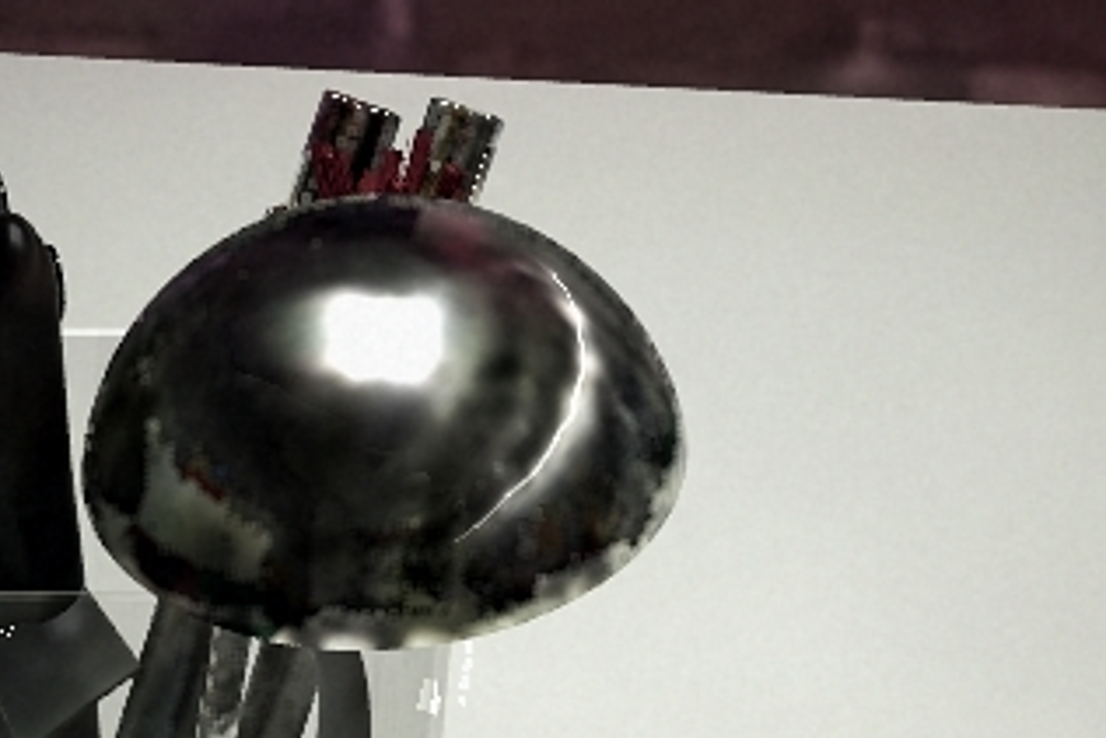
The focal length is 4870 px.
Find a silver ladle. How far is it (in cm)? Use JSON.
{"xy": [428, 445], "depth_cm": 67.4}
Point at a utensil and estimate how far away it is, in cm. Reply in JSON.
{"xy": [334, 187], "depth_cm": 79.5}
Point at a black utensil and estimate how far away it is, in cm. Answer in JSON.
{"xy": [19, 355], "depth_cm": 83.8}
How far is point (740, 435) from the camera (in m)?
1.248
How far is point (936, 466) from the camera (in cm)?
123.9
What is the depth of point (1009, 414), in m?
1.268
